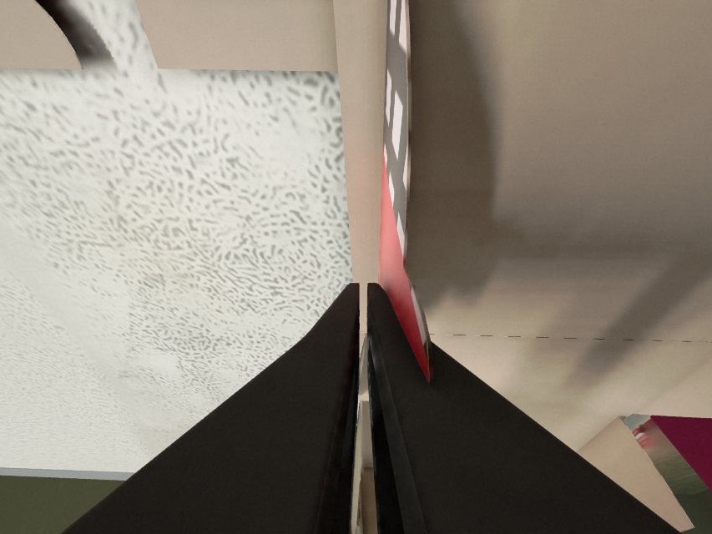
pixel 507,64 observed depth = 2.1 inches.
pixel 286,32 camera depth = 2.7 inches.
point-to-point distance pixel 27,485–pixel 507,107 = 72.1 inches.
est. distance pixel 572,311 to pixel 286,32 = 5.7 inches.
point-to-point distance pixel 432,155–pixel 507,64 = 0.9 inches.
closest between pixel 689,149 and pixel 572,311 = Pixel 689,149.
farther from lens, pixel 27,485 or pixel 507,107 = Pixel 27,485.
